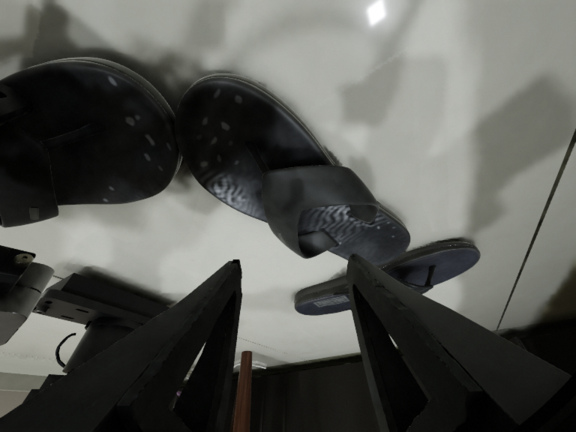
<question>Compared with the surface at (223, 160), is the surface at (28, 379) closer to the camera?</question>
<answer>no</answer>
<question>Compared with the surface at (255, 192), is the surface at (403, 50) closer to the camera?</question>
<answer>yes</answer>
<question>Give me the depth of the textured black flip flop at (232, 115).</question>
<answer>about 135 millimeters</answer>
<question>Work out how far the surface at (127, 56) is from the camera's viewpoint.</question>
<answer>about 127 millimeters</answer>
<question>Need depth of the surface at (454, 24) from the camera.</question>
<answer>about 121 millimeters</answer>
<question>How far away does the surface at (147, 143) sit from the point where this was shot?</question>
<answer>about 149 millimeters</answer>
